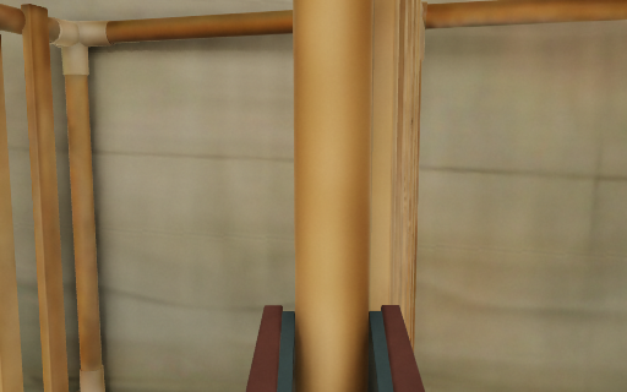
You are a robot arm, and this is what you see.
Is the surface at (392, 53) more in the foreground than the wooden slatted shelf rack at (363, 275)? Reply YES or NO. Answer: NO
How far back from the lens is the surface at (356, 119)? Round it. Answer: The surface at (356, 119) sits about 13 cm away.
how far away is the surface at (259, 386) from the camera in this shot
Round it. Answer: I'd say 13 cm.
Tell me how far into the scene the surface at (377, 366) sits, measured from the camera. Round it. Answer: The camera is 13 cm from the surface at (377, 366).
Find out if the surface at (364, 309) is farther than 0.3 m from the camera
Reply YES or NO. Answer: NO
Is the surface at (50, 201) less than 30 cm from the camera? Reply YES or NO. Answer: NO
